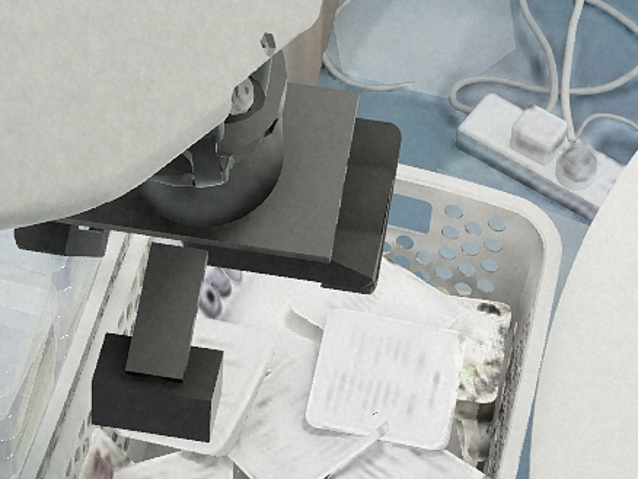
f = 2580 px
**The white printed card at column 361, row 355 and pixel column 69, row 181: which one is nearer to the camera? Reply in plain English.**
The nearer to the camera, of the white printed card at column 361, row 355 and pixel column 69, row 181, is pixel column 69, row 181.

**How far from the camera would you say pixel column 503, row 152 is? A rough figure will do. Reply in plain English.**
The z-distance from the camera to pixel column 503, row 152 is 89 in.

**Based on this photo, what's the distance between pixel column 341, row 358 and pixel column 69, row 181? A rough figure will do. Reply in plain English.**
Between pixel column 341, row 358 and pixel column 69, row 181, the distance is 19 in.

**Pixel column 532, row 239 — depth? A rough figure will do. Reply in plain English.**
The scene depth at pixel column 532, row 239 is 47 in.

**Out of pixel column 239, row 256 and pixel column 341, row 358, which is closer in? Reply in plain English.**
Comparing pixel column 239, row 256 and pixel column 341, row 358, the smaller distance from the camera belongs to pixel column 239, row 256.

**Looking at this photo, what's the depth of pixel column 479, row 457? A rough figure will do. Reply in plain English.**
From the viewpoint of this photo, pixel column 479, row 457 is 46 in away.

**How far is pixel column 468, row 436 from where the picture was taken? A rough figure will do. Reply in plain English.**
Relative to the camera, pixel column 468, row 436 sits at a depth of 47 in.

